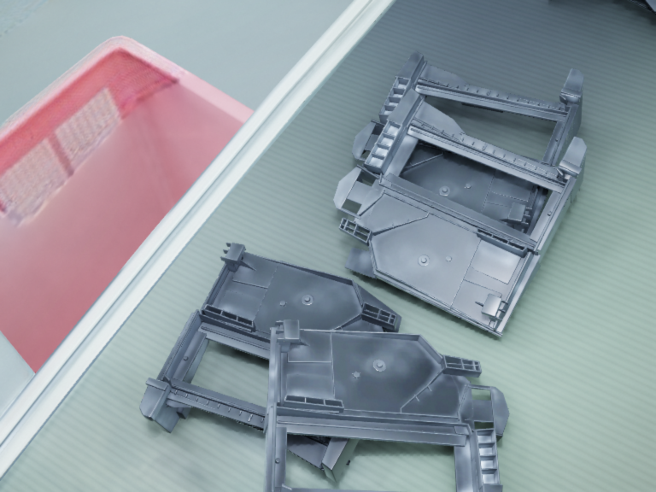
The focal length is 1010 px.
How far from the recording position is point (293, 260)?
3.008 feet

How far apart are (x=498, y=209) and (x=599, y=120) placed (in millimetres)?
162

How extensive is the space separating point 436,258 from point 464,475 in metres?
0.186

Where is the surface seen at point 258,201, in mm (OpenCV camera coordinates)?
(-66, -43, 964)

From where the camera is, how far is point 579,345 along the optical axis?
0.819m

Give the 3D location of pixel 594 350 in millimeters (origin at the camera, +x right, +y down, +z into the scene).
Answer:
(214, 84, 814)

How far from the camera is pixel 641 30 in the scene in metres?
1.006

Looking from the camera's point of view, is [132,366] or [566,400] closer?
[566,400]

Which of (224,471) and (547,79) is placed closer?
(224,471)

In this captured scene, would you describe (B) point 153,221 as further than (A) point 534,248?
Yes

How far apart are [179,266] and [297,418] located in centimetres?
25.0

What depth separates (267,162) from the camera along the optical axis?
991 mm

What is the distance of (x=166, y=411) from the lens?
0.813 m

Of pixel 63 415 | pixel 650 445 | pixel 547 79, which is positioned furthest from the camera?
pixel 547 79

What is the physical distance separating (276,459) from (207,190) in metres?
0.349

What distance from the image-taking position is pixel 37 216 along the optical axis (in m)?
1.663

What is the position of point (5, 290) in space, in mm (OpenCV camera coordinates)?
(-534, 74, 1678)

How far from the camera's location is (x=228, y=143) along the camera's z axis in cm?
101.1

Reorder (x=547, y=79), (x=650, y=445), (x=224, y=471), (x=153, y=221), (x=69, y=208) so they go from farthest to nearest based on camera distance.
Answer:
(x=153, y=221) > (x=69, y=208) > (x=547, y=79) > (x=224, y=471) > (x=650, y=445)

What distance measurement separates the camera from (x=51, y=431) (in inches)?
33.99

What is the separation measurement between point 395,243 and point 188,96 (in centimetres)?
79.5

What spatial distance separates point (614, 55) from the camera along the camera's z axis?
3.260ft

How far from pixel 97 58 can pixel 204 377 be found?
902mm
